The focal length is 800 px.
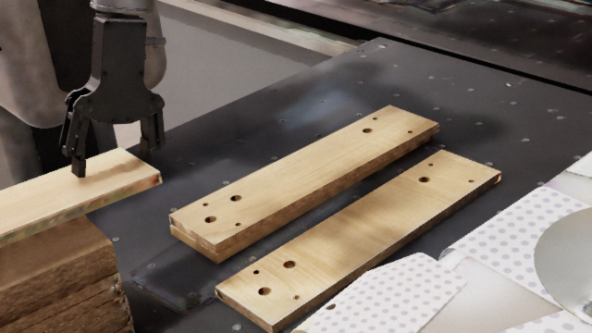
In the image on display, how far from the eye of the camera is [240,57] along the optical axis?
1.906 meters

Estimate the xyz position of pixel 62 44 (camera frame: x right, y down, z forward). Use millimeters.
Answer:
(-270, -140, 928)

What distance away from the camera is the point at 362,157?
39.91 inches

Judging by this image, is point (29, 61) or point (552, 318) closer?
point (552, 318)

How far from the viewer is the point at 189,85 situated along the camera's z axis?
2135 millimetres

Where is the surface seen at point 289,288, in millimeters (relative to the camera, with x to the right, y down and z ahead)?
(-7, 124, 819)

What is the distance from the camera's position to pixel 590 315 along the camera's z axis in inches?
23.55

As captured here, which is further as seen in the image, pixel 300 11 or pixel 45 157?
pixel 300 11

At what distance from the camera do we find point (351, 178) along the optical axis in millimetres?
993

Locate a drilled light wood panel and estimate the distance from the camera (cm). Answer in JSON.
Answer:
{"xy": [291, 277], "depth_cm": 83.3}

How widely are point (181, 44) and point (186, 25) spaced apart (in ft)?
0.231

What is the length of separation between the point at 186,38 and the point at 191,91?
154 mm

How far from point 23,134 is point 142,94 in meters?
0.447

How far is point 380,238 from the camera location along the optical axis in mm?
881

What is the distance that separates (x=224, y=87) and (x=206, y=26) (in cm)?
15.7

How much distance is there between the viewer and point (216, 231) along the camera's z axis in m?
0.896

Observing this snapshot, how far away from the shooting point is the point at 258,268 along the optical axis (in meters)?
0.851

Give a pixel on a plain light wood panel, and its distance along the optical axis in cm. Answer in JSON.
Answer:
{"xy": [127, 177], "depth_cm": 75.5}

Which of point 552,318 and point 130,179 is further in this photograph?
point 130,179
